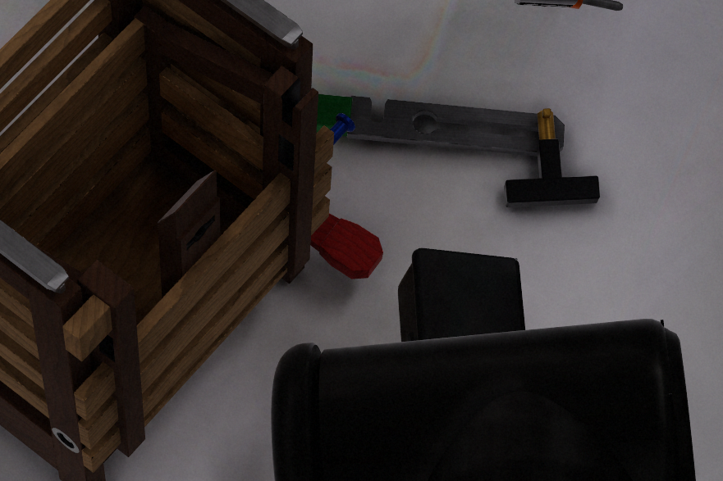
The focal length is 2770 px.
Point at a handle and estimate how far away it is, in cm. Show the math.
Pixel: (568, 193)
Edge pixels: (547, 108), (552, 205)
Apparent size = sqrt((552 - 547)**2 + (205 - 108)**2) = 97 px
True size ~ 4.8 cm
Depth = focal length * true size / apparent size = 2770 * 4.8 / 97 = 137.1 cm
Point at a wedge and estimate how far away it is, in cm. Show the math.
Pixel: (331, 242)
Edge pixels: (333, 266), (360, 226)
Apparent size = sqrt((360 - 333)**2 + (266 - 226)**2) = 48 px
True size ~ 2.3 cm
Depth = focal length * true size / apparent size = 2770 * 2.3 / 48 = 132.7 cm
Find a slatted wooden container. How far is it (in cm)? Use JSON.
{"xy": [144, 325], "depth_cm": 117.0}
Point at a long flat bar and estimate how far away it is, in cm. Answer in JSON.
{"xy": [401, 114], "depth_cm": 137.7}
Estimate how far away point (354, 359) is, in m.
0.858
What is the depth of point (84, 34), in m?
1.197
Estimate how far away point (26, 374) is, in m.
1.202
